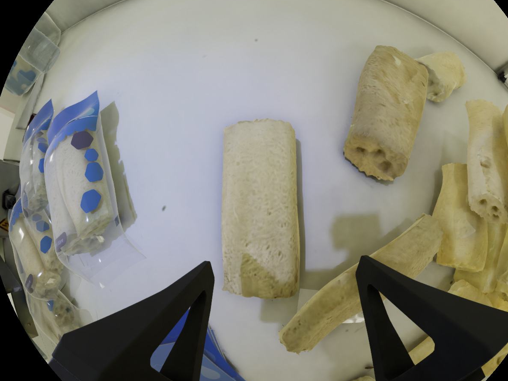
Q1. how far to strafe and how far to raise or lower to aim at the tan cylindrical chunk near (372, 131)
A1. Right by 7.3 cm; up by 6.0 cm

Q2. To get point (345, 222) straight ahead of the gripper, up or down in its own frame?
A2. Down

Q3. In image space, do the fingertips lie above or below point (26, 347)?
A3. Above

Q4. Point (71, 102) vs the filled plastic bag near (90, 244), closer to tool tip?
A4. The filled plastic bag near (90, 244)

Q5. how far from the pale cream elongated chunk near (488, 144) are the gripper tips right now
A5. 20.0 cm

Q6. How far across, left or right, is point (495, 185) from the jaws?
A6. Right by 16.6 cm

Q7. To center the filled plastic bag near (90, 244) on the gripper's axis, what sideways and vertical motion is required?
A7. Left by 17.8 cm; down by 2.4 cm

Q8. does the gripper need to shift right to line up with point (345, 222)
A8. Yes

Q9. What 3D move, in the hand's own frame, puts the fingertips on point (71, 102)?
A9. Left by 37.0 cm; up by 13.7 cm; forward by 17.2 cm

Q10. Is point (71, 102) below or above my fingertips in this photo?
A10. Above

